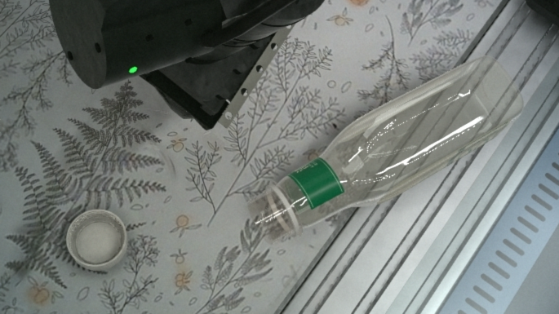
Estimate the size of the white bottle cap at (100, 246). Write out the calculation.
Physical size ~ 4.2 cm
Opposite edges: (83, 212), (111, 267)
Apparent size = sqrt((111 - 83)**2 + (267 - 212)**2) = 62 px
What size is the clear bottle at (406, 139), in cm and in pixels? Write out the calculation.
Physical size ~ 21.2 cm
Opposite edges: (257, 228), (510, 78)
Apparent size = sqrt((510 - 257)**2 + (228 - 78)**2) = 294 px
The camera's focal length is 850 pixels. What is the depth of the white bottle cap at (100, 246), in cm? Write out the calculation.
Distance = focal length * physical size / apparent size = 850 * 4.2 / 62 = 57.6 cm
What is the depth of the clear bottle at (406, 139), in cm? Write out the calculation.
Distance = focal length * physical size / apparent size = 850 * 21.2 / 294 = 61.3 cm
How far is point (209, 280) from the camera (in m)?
0.60
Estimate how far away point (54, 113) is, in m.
0.63
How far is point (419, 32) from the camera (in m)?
0.69
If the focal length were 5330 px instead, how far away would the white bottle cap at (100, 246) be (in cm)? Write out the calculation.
Distance = focal length * physical size / apparent size = 5330 * 4.2 / 62 = 361.1 cm
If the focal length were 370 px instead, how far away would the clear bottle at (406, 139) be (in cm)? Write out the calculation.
Distance = focal length * physical size / apparent size = 370 * 21.2 / 294 = 26.7 cm
